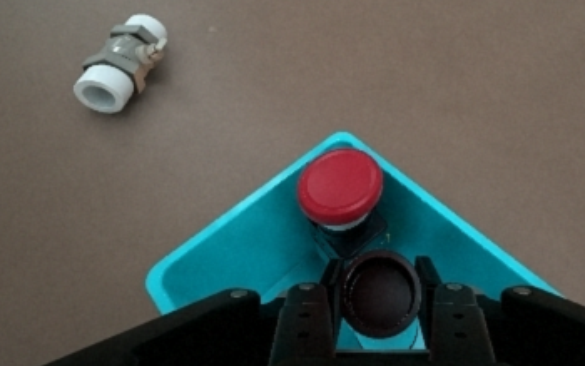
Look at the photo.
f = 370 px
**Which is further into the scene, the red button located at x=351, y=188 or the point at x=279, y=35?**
the point at x=279, y=35

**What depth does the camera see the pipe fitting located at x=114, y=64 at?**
12.8 inches

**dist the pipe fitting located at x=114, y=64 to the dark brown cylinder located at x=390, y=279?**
11.1 inches

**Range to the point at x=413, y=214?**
6.9 inches

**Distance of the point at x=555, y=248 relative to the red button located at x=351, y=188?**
5.9 inches

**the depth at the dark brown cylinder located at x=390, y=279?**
5.8 inches

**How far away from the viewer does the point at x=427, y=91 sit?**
11.7 inches

